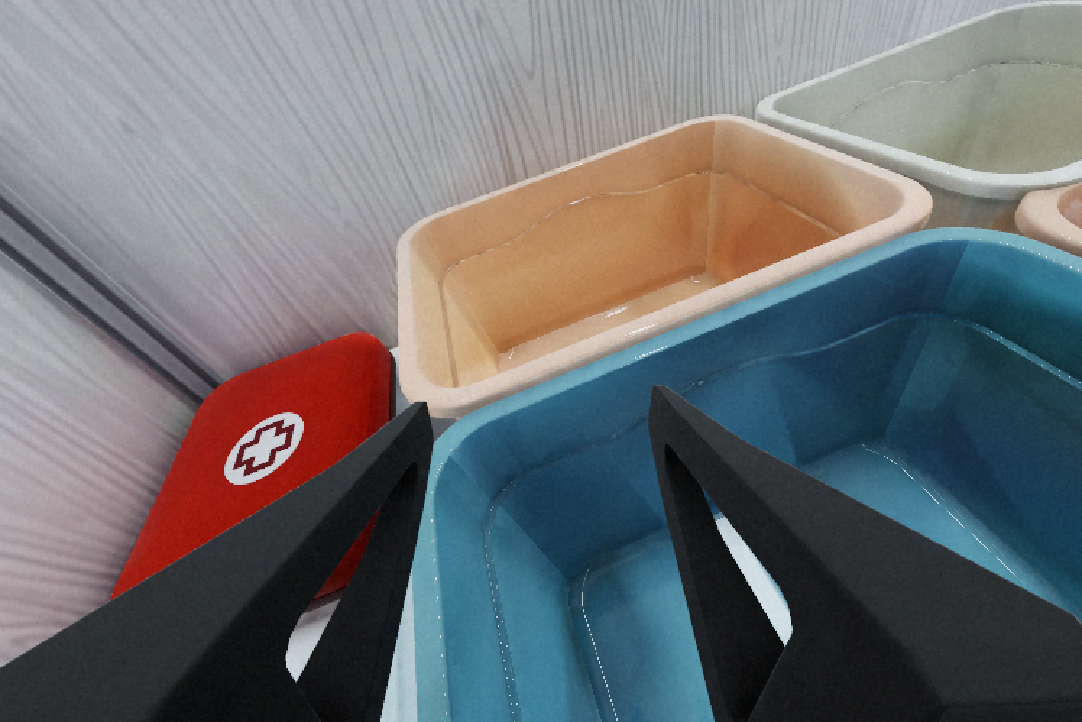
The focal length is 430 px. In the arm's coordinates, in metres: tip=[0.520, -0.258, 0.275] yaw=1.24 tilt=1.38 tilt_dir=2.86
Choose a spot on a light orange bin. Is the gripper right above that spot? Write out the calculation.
Light orange bin: at (648, 222)
Where the gripper would land: (639, 638)
Gap right in the image ≈ 0.077 m
Gap up in the image ≈ 0.317 m
Image right, in the arm's axes = (cos(yaw), sin(yaw)) = (cos(1.24), sin(1.24)) = (0.325, 0.946)
Image up, in the arm's axes = (-sin(yaw), cos(yaw)) = (-0.946, 0.325)
Move = gap right · image right + gap up · image up = 0.077 · (0.325, 0.946) + 0.317 · (-0.946, 0.325) = (-0.275, 0.176) m
Target = tip + move = (0.520, -0.258) + (-0.275, 0.176) = (0.245, -0.082) m
Distance to move = √((-0.275)² + 0.176²) = 0.326 m
Lined up (within 0.02 m)? 0.326 ≥ 0.02, so no
